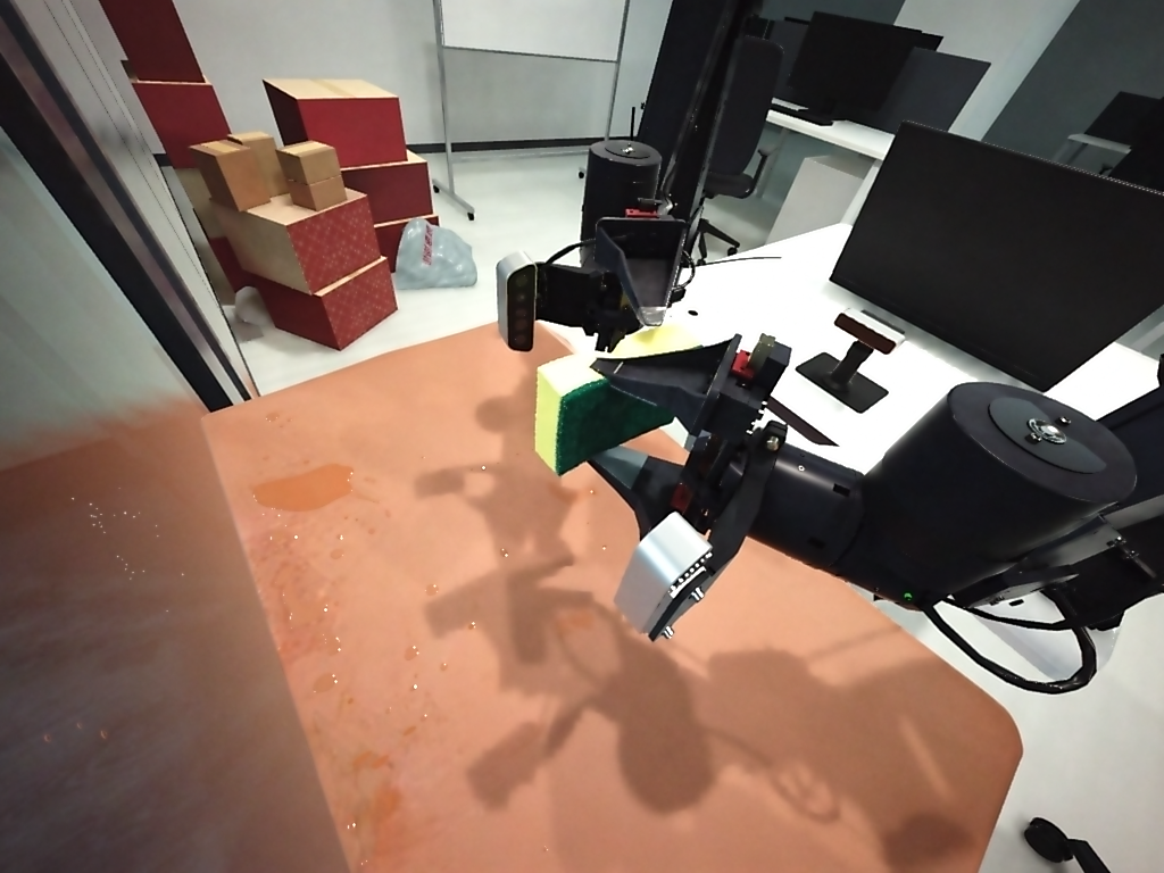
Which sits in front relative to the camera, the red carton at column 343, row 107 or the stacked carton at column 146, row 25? the stacked carton
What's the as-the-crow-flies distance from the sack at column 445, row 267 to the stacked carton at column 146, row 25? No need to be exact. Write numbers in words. one hundred four centimetres
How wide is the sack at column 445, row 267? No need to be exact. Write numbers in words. thirty-five centimetres
